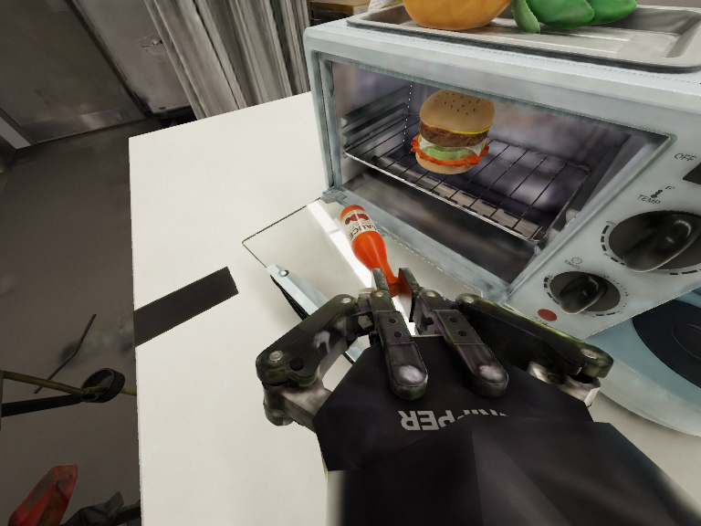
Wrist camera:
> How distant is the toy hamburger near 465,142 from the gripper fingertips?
The fingertips are 153 millimetres from the toy hamburger near 465,142.
